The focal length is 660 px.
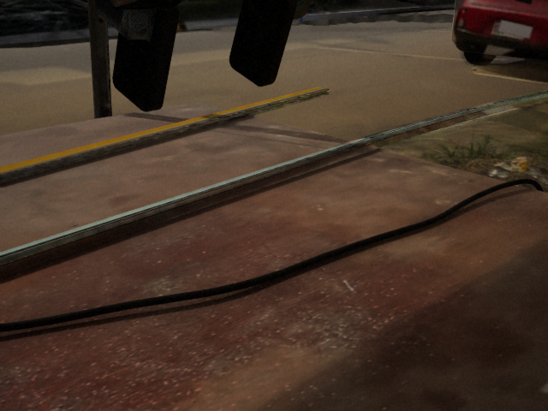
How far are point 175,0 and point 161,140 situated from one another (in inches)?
40.36

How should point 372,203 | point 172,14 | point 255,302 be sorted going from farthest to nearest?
1. point 372,203
2. point 255,302
3. point 172,14

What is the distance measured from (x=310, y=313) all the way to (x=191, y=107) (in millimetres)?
929

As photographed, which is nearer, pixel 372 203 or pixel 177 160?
pixel 372 203

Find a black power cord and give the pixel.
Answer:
[485,193]

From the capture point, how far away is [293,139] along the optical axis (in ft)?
3.94

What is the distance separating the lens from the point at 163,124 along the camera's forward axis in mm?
1324

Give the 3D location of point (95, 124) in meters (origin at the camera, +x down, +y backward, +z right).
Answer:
(-0.164, -1.336, -0.362)

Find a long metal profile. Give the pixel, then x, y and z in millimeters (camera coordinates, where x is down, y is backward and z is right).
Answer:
(260,178), at (-39, -965, -19)

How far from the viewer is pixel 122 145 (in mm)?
1149

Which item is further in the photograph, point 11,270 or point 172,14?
point 11,270

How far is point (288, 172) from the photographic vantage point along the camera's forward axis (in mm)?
984

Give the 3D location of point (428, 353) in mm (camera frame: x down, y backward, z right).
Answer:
(126, -561, 132)

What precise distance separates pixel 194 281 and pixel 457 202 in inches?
15.58

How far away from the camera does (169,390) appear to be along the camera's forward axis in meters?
0.52

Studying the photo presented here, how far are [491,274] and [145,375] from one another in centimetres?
37.4

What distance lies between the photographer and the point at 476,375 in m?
0.53

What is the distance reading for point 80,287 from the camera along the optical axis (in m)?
0.68

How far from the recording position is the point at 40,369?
0.55 metres
